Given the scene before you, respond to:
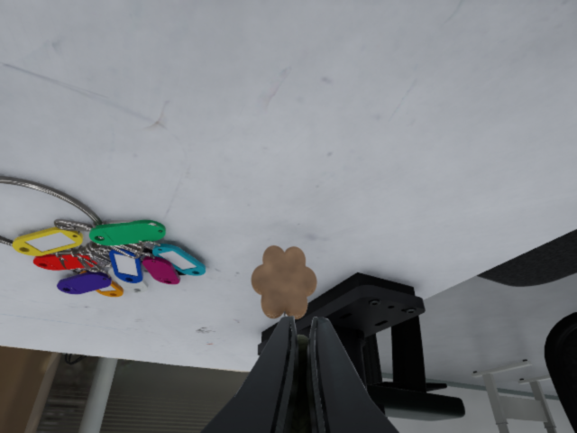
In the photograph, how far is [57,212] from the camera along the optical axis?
23.2 cm

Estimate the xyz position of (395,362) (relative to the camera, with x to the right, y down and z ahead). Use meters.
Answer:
(0.177, 0.241, 0.615)

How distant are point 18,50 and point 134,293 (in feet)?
0.79

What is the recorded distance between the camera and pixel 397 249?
275 mm

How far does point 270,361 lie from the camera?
2.87 inches

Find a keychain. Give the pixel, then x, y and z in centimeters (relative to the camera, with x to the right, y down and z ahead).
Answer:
[290,277], at (0.1, 3.5, 21.5)

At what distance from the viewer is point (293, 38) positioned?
14.1cm

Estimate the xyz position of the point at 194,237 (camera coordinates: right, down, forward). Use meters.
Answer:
(-0.066, 0.015, 0.259)

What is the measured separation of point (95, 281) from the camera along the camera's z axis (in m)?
0.30

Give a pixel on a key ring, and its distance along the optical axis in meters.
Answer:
(160,258), 0.268 meters

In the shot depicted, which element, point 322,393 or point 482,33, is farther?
point 482,33

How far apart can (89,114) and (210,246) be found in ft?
0.41

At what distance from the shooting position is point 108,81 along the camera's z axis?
0.509 ft

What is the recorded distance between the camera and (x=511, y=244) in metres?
0.27

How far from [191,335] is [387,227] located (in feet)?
0.97

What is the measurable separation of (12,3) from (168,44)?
52 millimetres

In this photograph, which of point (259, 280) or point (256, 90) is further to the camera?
point (259, 280)

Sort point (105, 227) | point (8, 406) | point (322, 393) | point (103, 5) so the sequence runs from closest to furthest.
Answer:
1. point (322, 393)
2. point (103, 5)
3. point (105, 227)
4. point (8, 406)

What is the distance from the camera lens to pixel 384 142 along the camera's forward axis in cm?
18.6
